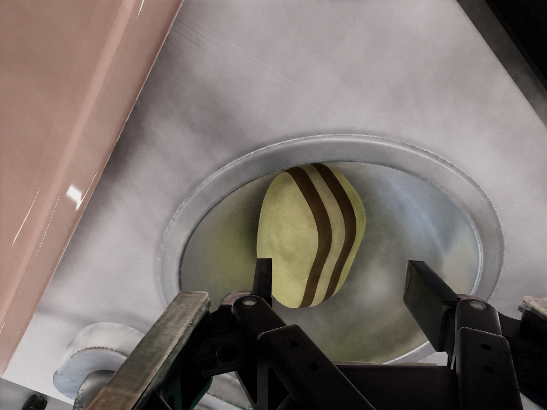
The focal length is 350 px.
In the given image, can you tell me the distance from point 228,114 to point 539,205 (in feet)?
0.434

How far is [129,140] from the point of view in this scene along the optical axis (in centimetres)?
13.2

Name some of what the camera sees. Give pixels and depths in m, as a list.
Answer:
- yellow plush (310, 230): 0.159 m

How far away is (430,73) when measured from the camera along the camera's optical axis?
0.386ft

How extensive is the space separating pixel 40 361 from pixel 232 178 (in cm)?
17.5

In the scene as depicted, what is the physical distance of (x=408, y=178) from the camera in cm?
17.9

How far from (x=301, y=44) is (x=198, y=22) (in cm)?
3.3

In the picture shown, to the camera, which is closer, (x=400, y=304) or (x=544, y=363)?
(x=544, y=363)

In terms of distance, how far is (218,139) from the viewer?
131 mm

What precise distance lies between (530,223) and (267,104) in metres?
0.124

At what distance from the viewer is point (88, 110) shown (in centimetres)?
8.6

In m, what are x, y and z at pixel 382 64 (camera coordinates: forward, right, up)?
(0.116, 0.036, 0.046)

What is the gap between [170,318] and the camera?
10.1 centimetres

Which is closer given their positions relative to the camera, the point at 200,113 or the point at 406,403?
the point at 406,403

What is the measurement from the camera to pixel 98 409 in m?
0.070

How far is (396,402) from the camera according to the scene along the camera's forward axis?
81 mm

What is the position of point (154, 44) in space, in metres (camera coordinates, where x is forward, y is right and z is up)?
(0.076, -0.026, 0.035)

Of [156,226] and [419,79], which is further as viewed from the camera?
[156,226]
